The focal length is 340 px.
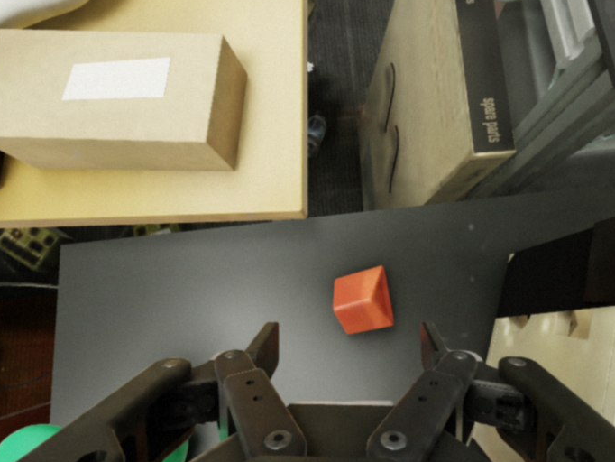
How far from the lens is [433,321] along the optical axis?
257mm

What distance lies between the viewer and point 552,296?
0.573 feet

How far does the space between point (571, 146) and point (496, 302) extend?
0.18m

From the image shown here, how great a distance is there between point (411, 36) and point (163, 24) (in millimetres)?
400

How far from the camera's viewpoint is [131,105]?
10.34 inches

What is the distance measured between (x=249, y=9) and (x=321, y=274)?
0.789 ft

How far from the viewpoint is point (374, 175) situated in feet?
2.81

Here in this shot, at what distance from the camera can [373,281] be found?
0.816ft

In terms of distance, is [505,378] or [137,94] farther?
[137,94]

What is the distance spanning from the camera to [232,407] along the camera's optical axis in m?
0.10

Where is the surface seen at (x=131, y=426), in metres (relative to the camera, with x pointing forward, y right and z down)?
(0.103, -0.046, 0.054)

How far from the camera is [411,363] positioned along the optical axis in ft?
0.83

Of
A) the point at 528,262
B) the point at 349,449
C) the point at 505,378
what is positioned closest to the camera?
the point at 349,449

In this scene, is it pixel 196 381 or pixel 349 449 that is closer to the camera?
pixel 349 449

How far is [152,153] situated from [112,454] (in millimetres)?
224

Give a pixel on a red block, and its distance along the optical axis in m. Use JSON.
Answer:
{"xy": [362, 292], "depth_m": 0.241}

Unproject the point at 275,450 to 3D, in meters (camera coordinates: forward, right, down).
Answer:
(0.073, -0.005, 0.046)

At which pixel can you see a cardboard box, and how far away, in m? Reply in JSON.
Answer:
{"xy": [194, 121], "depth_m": 0.253}

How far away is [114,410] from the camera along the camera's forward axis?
10.2cm
